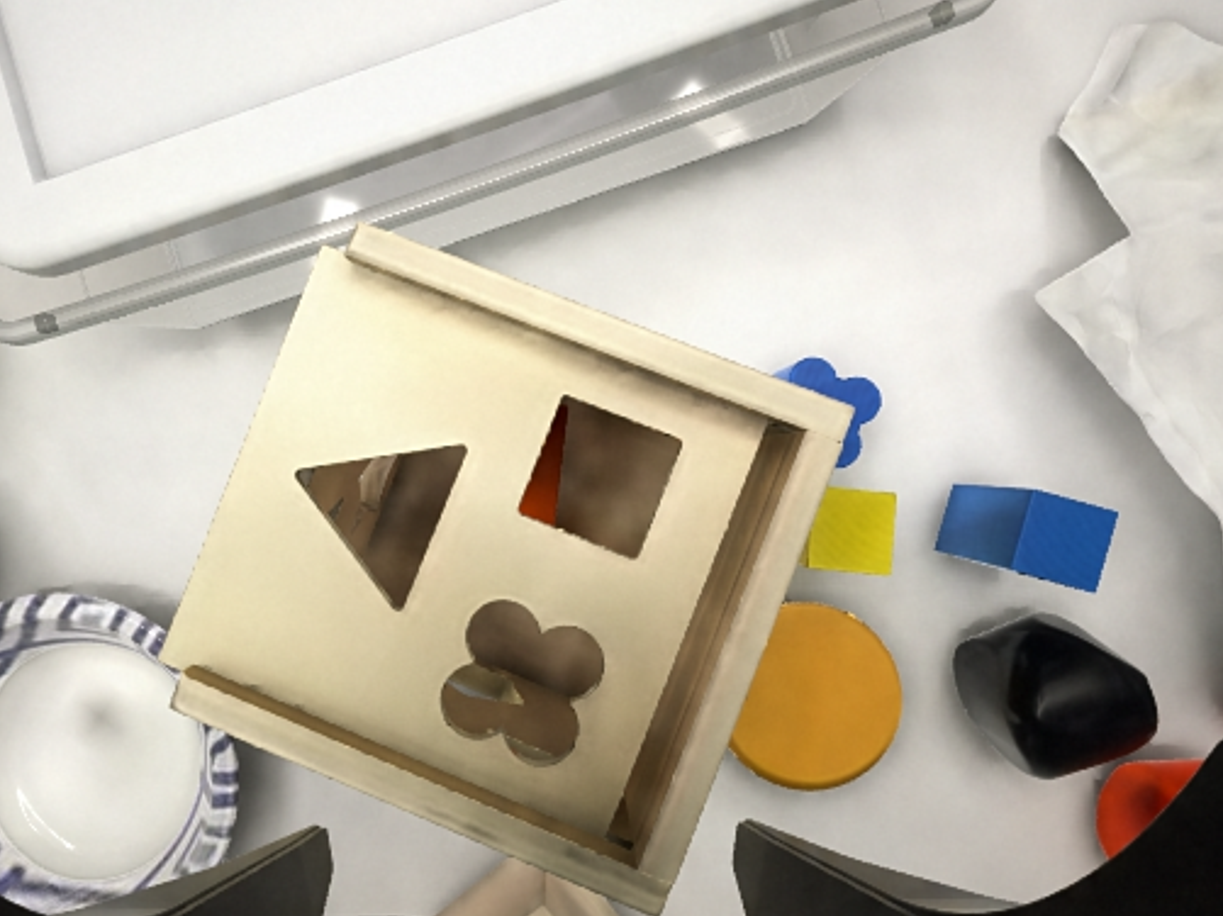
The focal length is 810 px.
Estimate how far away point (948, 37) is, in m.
0.346
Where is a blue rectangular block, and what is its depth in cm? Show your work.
Position in the image: (987, 527)
Edges: (945, 510), (1108, 552)
Span in the image = √((1108 - 945)² + (552 - 510)²) = 168 px
True span ≈ 6.2 cm
Distance = focal length · true span / span in the image = 810 · 6.2 / 168 = 29.9 cm
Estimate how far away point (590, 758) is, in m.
0.218
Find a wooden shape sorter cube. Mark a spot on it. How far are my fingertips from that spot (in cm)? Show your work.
Where the fingertips would meet: pixel (531, 842), depth ≈ 15.0 cm
Wooden shape sorter cube: pixel (434, 412), depth ≈ 22.4 cm
Forward = object depth - fingertip depth = 22.4 - 15.0 = 7.4 cm
Right of the fingertips ≈ -2.5 cm
Down from the fingertips ≈ -8.2 cm
Total distance = √(forward² + right² + down²) = √(7.4² + (-2.5)² + (-8.2)²) = 11.3 cm
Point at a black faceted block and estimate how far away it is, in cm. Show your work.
Position in the image: (1070, 688)
Edges: (975, 725), (1132, 663)
Span in the image = √((1132 - 975)² + (725 - 663)²) = 169 px
True span ≈ 6.1 cm
Distance = focal length · true span / span in the image = 810 · 6.1 / 169 = 29.2 cm
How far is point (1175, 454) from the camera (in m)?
0.284
